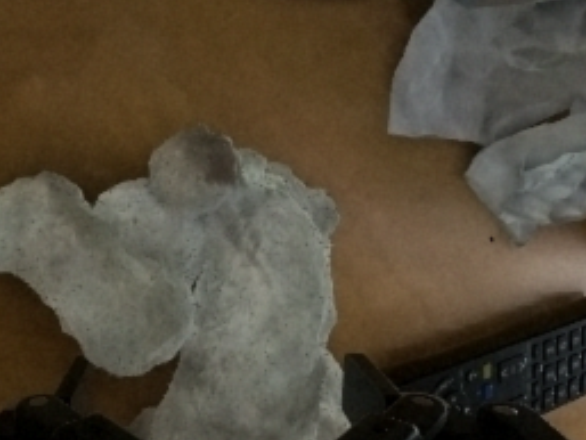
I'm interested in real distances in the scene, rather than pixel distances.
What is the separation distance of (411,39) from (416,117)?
0.035 meters

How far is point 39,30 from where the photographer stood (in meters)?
0.174

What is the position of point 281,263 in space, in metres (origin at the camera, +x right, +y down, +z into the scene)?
(-0.005, 0.014, 0.159)

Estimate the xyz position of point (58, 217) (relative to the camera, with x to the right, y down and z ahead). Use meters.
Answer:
(-0.072, -0.001, 0.148)

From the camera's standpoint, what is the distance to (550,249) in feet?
1.134

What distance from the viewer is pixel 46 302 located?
15.3 cm

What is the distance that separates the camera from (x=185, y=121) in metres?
0.207

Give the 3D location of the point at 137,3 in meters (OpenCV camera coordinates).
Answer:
(-0.059, -0.079, 0.193)

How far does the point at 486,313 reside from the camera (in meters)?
0.320

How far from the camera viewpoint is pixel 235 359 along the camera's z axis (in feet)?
0.513

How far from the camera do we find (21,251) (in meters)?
0.147

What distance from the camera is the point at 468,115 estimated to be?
0.936ft

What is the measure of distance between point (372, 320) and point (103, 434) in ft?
0.611

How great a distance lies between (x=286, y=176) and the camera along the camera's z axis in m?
0.191
